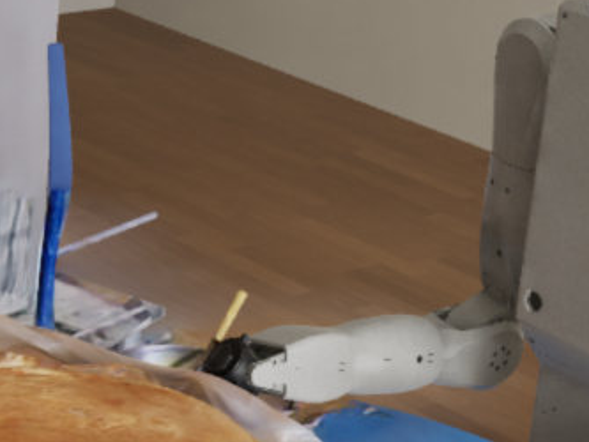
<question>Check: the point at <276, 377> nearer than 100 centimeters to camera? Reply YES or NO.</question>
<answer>NO</answer>
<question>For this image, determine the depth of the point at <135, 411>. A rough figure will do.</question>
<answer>247 centimeters</answer>
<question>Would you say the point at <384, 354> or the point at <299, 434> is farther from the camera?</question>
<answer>the point at <384, 354></answer>
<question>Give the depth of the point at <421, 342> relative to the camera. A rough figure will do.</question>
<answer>289 centimeters</answer>
